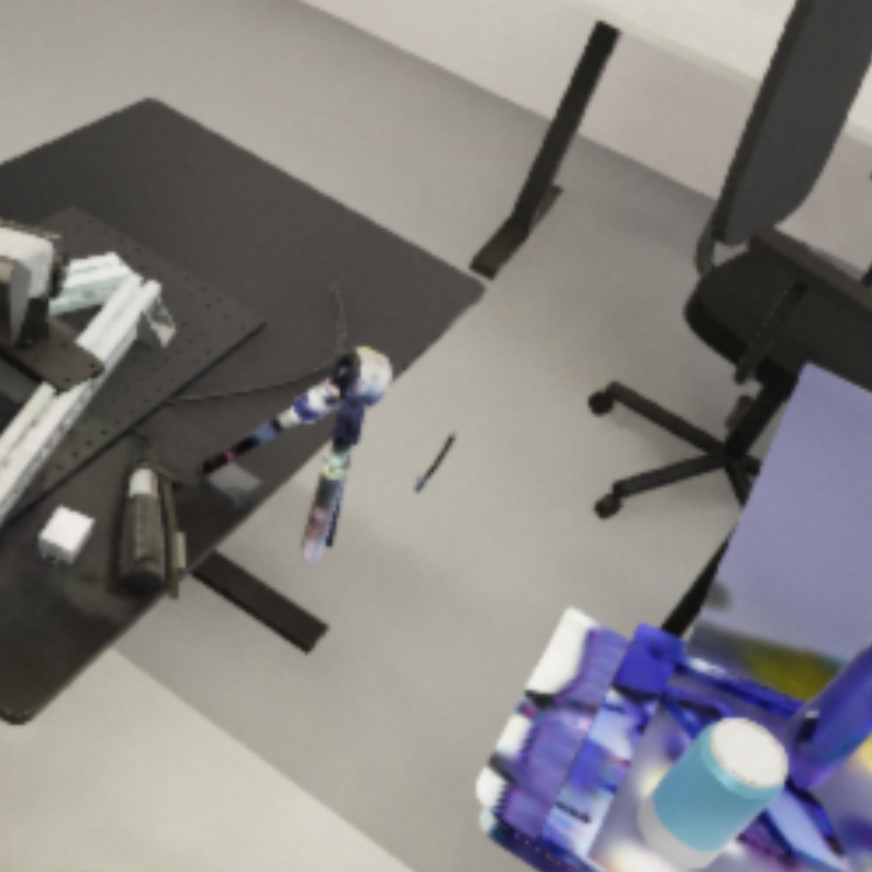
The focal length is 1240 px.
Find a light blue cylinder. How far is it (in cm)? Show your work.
Pixel: (677, 817)
Edge pixels: (653, 850), (770, 733)
Apparent size = sqrt((770 - 653)^2 + (850 - 733)^2) = 165 px
Physical size ≈ 14.3 cm
Depth = focal length * physical size / apparent size = 1240 * 14.3 / 165 = 107.5 cm
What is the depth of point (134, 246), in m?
1.566
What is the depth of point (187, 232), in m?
1.642
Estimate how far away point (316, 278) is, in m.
1.644
